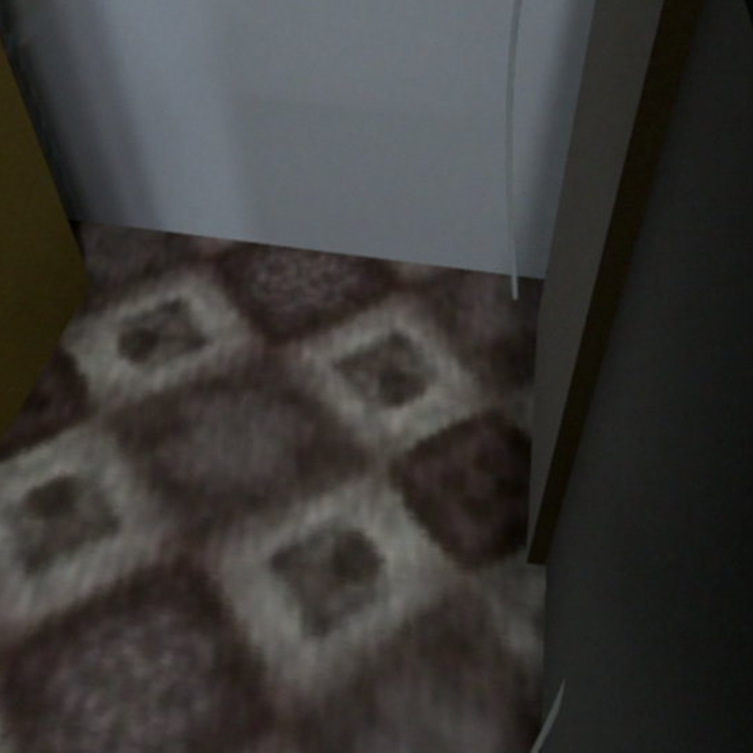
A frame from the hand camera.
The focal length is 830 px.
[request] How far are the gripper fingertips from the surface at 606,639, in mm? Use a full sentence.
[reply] The straight-line distance between the gripper tips and the surface at 606,639 is 414 millimeters.
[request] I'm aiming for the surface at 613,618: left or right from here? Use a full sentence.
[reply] The lateral correction needed for the surface at 613,618 is to the right.
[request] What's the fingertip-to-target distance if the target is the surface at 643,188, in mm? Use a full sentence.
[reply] Measured at the fingertips, my distance to the surface at 643,188 is 422 millimeters.
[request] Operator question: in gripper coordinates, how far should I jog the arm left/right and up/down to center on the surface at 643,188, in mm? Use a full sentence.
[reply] In the end effector's frame, pointing the fingers straight at the surface at 643,188 calls for a shift of 148 millimeters to the right and 80 millimeters up.
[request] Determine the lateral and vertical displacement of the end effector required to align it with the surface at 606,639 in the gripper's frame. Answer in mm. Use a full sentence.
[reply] The alignment correction needed for the surface at 606,639 in gripper coordinates is 125 millimeters to the right and 171 millimeters down.
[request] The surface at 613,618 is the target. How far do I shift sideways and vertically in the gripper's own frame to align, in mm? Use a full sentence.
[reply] To line the gripper up with the surface at 613,618 in its own frame, it should move 125 millimeters to the right and 154 millimeters down.
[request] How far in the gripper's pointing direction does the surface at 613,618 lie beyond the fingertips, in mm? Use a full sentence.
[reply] The gripper's remaining advance to be level with the surface at 613,618 is 345 millimeters.
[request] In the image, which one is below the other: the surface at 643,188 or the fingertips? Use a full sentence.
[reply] The fingertips appear below the surface at 643,188 in the image.
